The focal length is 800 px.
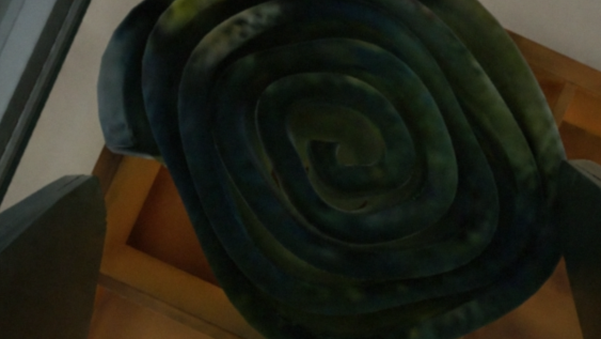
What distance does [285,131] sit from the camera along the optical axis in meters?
0.150

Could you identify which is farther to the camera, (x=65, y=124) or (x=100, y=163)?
(x=65, y=124)

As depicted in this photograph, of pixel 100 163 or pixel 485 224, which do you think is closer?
pixel 485 224

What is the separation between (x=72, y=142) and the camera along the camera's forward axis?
0.743 ft

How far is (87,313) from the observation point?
14.3cm

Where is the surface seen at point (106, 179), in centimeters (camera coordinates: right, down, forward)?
(-4.3, 0.2, 17.6)

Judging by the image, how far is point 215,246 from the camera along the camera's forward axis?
0.510 ft

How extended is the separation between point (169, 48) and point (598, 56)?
0.424ft

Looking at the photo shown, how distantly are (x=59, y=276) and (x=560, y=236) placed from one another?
9.0 cm

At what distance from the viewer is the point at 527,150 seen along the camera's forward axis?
0.152 meters

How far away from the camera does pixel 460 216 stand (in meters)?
0.159

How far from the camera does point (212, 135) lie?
0.507 ft

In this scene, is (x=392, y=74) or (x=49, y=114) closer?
(x=392, y=74)

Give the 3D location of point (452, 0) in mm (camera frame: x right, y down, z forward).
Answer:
(29, -32, 152)

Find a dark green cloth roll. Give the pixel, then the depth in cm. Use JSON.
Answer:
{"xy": [369, 107], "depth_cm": 14.3}

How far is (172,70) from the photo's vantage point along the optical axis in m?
0.158

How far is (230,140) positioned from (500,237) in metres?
0.057

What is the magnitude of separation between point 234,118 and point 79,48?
3.75 inches
